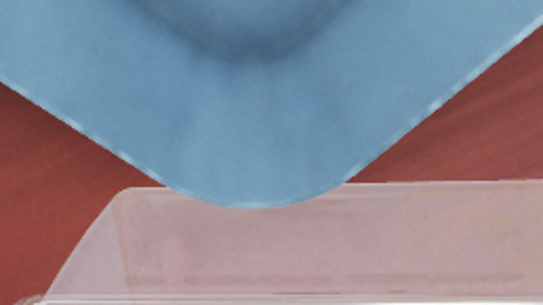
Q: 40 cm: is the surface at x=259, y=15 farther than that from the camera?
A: No
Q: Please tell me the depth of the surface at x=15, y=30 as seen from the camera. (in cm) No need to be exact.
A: 13
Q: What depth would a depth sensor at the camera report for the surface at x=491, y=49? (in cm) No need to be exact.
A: 13
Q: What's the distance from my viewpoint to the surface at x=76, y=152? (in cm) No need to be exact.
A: 19
